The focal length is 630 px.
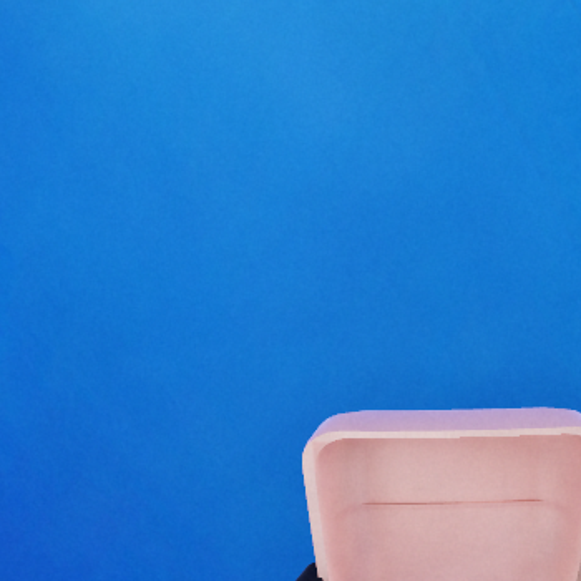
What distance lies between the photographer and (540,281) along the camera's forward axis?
0.096 m

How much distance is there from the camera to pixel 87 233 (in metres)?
0.108

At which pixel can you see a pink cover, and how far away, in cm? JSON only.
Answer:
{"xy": [420, 573], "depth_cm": 10.0}

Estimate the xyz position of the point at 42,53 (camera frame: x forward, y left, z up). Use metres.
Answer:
(0.098, 0.044, 0.039)

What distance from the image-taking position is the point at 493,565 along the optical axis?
9.7cm

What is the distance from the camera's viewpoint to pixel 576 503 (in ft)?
0.277

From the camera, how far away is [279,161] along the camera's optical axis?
0.097m

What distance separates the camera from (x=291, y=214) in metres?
0.100

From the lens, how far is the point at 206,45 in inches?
3.66

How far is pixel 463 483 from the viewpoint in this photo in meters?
0.092

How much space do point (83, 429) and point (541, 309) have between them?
0.300 feet

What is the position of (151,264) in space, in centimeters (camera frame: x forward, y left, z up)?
(10.8, 2.4, 0.4)
